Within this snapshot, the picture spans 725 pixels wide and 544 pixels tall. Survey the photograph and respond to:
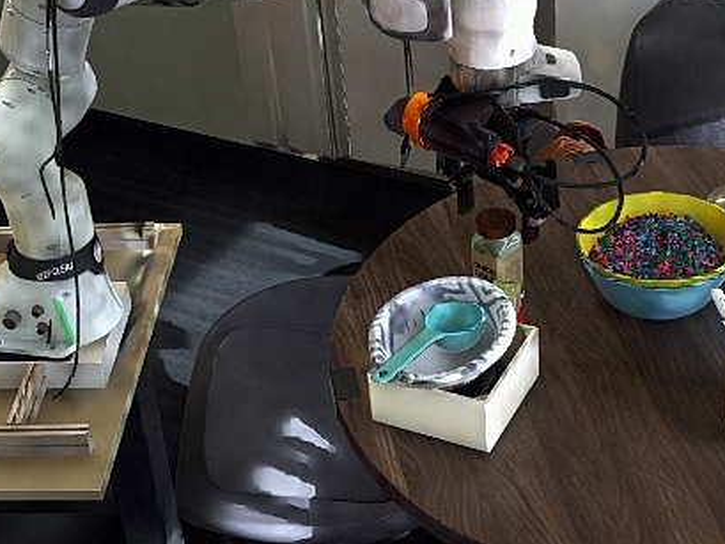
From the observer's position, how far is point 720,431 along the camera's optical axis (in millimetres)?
1447

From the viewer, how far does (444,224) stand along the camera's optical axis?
1791 millimetres

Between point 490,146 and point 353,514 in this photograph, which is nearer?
point 490,146

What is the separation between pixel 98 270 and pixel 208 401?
0.572 m

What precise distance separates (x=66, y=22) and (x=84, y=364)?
1.685 ft

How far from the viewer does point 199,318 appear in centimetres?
342.5

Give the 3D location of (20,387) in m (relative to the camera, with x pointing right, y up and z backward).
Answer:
(-0.467, -0.157, -1.994)

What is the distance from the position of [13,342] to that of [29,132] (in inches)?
14.08

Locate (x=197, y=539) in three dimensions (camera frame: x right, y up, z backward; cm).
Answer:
(-30.1, -48.9, -268.0)

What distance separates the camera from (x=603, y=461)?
4.678 ft

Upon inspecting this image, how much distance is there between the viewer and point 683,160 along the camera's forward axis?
6.112ft

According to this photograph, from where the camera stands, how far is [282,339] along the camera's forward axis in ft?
8.845

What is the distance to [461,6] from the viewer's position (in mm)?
1409

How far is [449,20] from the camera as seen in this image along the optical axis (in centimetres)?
142.8

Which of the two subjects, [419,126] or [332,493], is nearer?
[419,126]

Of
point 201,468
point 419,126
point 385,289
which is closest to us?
point 419,126

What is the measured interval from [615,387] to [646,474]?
131mm
